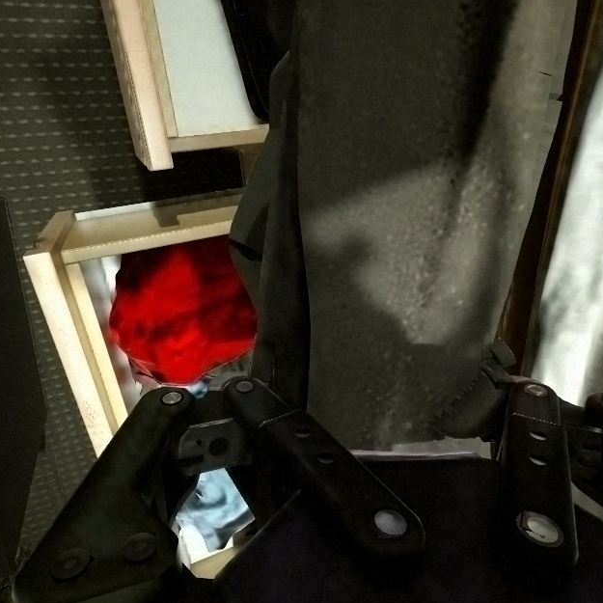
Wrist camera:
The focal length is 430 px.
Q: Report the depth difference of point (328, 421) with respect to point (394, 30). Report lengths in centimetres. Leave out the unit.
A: 2.9
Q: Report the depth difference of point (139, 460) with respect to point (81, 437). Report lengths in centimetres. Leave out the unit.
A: -106.6
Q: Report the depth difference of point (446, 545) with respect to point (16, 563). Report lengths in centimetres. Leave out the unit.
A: -113.5
